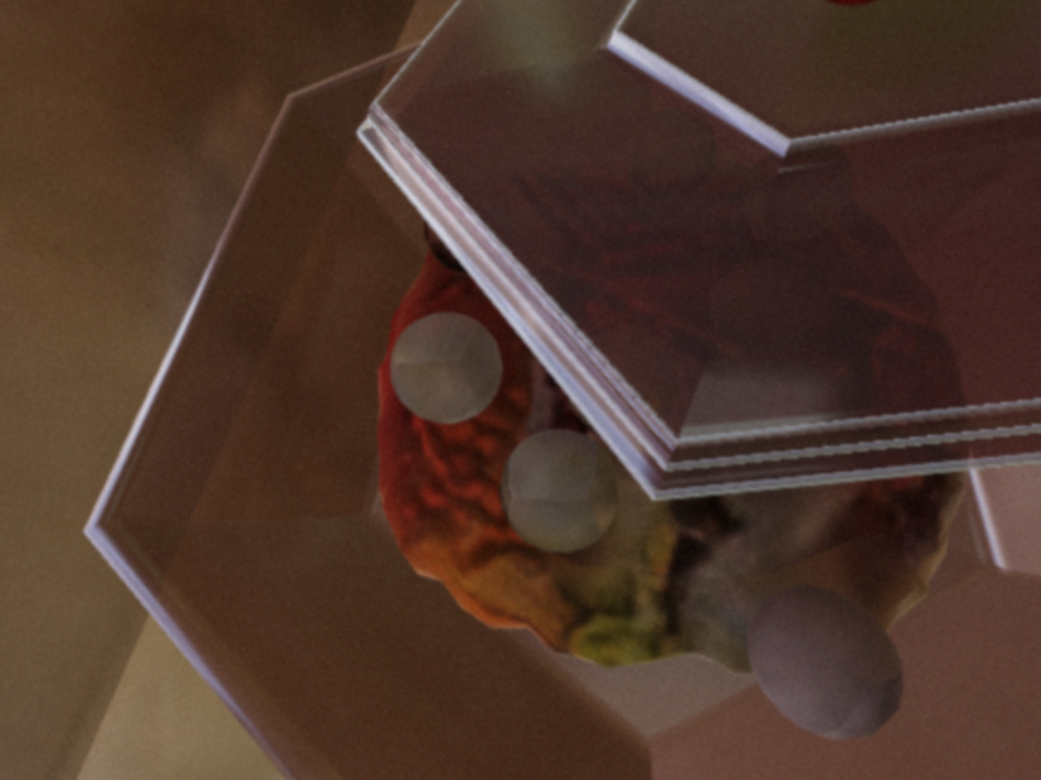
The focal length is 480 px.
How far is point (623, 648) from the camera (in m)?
0.109
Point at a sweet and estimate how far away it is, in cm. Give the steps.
Location: (810, 637)
Edge pixels: (778, 708), (871, 614)
Apparent size = √((871 − 778)² + (708 − 614)²) = 132 px
Real size ≈ 2.6 cm
Depth = focal length × real size / apparent size = 480 × 2.6 / 132 = 9.5 cm
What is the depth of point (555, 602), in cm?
11.3
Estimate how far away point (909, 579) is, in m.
0.106
